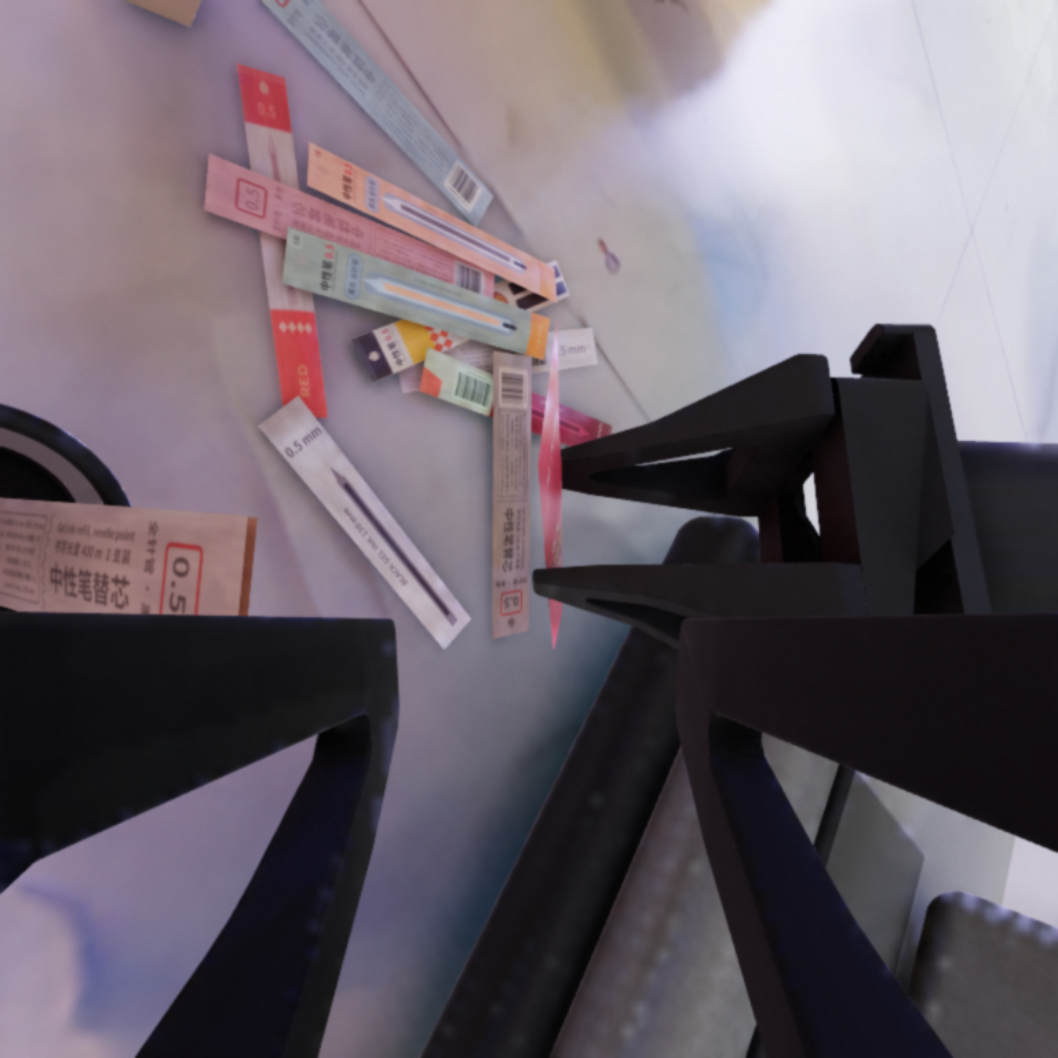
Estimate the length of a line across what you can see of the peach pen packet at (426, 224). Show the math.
Real size ≈ 17.1 cm
Edges: (308, 163), (556, 291)
Apparent size = √((556 - 308)² + (291 - 163)²) = 279 px
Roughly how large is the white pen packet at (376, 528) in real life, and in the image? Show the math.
Real size ≈ 17.2 cm
Edges: (278, 410), (460, 630)
Apparent size = √((460 - 278)² + (630 - 410)²) = 286 px
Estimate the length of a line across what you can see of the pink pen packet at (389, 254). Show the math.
Real size ≈ 16.7 cm
Edges: (206, 181), (493, 296)
Apparent size = √((493 - 206)² + (296 - 181)²) = 309 px
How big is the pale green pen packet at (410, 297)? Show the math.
Real size ≈ 17.3 cm
Edges: (285, 254), (545, 345)
Apparent size = √((545 - 285)² + (345 - 254)²) = 275 px
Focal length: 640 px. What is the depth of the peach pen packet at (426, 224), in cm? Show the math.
Depth = focal length · real size / apparent size = 640 · 17.1 / 279 = 39.2 cm
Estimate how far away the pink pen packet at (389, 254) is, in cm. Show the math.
Depth = focal length · real size / apparent size = 640 · 16.7 / 309 = 34.6 cm
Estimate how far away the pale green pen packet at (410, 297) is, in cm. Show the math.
Depth = focal length · real size / apparent size = 640 · 17.3 / 275 = 40.3 cm
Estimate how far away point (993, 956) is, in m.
0.362
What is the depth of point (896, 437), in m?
0.156
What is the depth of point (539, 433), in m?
0.449
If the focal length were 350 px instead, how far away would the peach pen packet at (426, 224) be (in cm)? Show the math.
Depth = focal length · real size / apparent size = 350 · 17.1 / 279 = 21.5 cm
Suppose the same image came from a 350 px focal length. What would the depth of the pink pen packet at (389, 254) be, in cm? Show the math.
Depth = focal length · real size / apparent size = 350 · 16.7 / 309 = 18.9 cm
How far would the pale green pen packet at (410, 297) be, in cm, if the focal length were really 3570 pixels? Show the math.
Depth = focal length · real size / apparent size = 3570 · 17.3 / 275 = 224.6 cm
